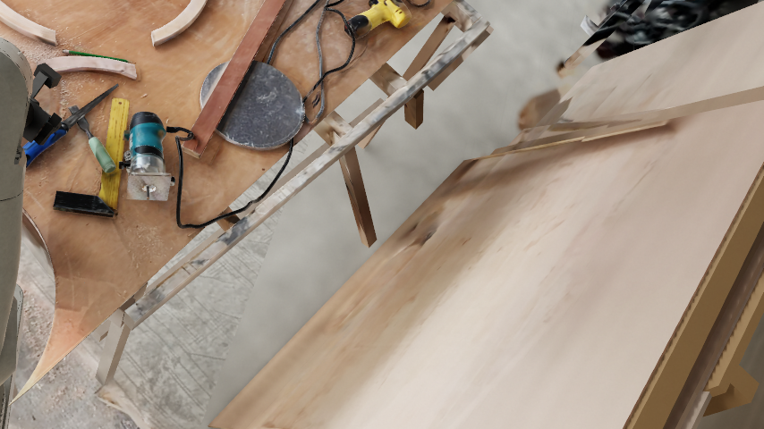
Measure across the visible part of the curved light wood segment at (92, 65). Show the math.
Actual span ≈ 20.6 cm
Opposite edges: (41, 60), (135, 70)
Apparent span = sqrt((135 - 41)^2 + (70 - 60)^2) = 95 px
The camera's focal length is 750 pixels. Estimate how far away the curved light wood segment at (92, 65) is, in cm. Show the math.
Distance = focal length * actual span / apparent span = 750 * 20.6 / 95 = 162.6 cm
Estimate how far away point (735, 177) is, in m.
1.762
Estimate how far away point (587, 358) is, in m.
1.490
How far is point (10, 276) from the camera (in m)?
1.022
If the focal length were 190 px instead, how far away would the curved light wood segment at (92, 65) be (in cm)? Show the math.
Distance = focal length * actual span / apparent span = 190 * 20.6 / 95 = 41.2 cm
